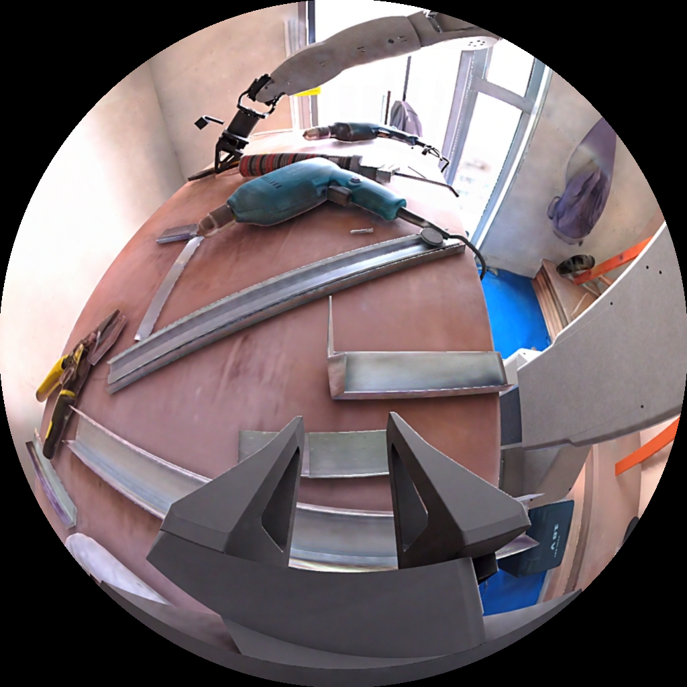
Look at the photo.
Operator: What's the straight distance from the steel try square @ (174,275) over to the teal corded drill @ (267,194)?
A) 7.8 cm B) 15.6 cm
Robot: B)
Operator: How far does the grey metal channel @ (219,320) lie from the point of view of this shot?
A) 32.0 cm B) 20.7 cm
Robot: B)
Operator: how much deeper in the frame is the steel try square @ (174,275) than the surface at (135,437)
A) 8.9 cm B) 5.4 cm
Robot: A)
Operator: Determine the additional camera distance of the teal corded drill @ (267,194) over the surface at (308,484).
A) 4.3 cm B) 16.7 cm C) 8.5 cm
Robot: C)
Operator: As seen in the photo, which lies farther from the camera: the silver bracket @ (449,372) or the surface at (395,428)?
A) the silver bracket @ (449,372) B) the surface at (395,428)
Robot: A)
